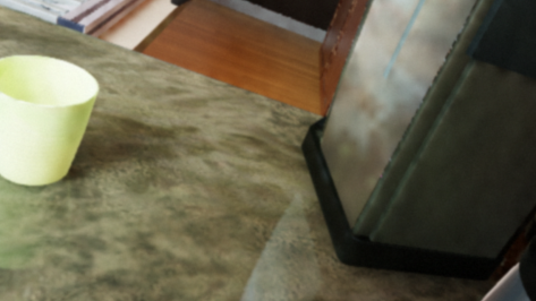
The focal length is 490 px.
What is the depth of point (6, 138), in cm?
36.1
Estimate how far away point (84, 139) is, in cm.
46.5
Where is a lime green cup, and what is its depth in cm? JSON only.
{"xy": [24, 93], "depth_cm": 40.6}
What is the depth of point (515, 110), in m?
0.397
